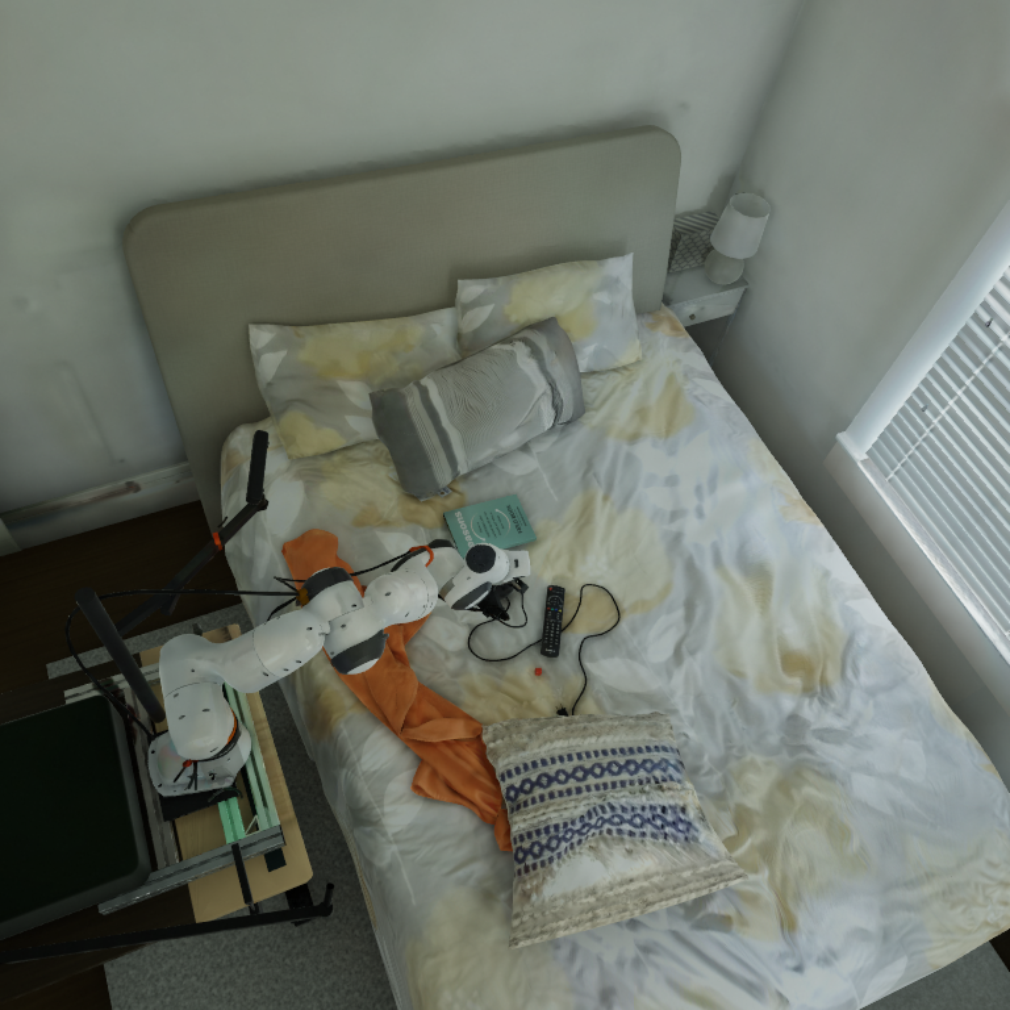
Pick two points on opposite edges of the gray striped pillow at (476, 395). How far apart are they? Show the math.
Actual span ≈ 31.2 cm
Endpoints: (461, 359), (502, 456)
Span in the image = √((502 − 461)² + (456 − 359)²) = 105 px
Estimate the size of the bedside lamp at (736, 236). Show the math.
Actual span ≈ 32.3 cm
Endpoints: (714, 282), (757, 196)
Span in the image = √((757 − 714)² + (282 − 196)²) = 96 px
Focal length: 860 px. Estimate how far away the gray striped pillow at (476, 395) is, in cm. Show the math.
Distance from the camera = focal length × actual span / span in the image = 860 × 31.2 / 105 = 255.5 cm
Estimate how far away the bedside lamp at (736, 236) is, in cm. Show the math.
Distance from the camera = focal length × actual span / span in the image = 860 × 32.3 / 96 = 289.4 cm
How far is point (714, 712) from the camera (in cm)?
229.2
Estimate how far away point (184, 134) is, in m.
2.10
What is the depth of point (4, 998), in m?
1.71
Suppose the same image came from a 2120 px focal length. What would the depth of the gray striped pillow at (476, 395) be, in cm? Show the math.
Distance from the camera = focal length × actual span / span in the image = 2120 × 31.2 / 105 = 629.9 cm
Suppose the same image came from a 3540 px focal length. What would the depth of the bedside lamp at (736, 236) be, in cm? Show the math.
Distance from the camera = focal length × actual span / span in the image = 3540 × 32.3 / 96 = 1191.1 cm
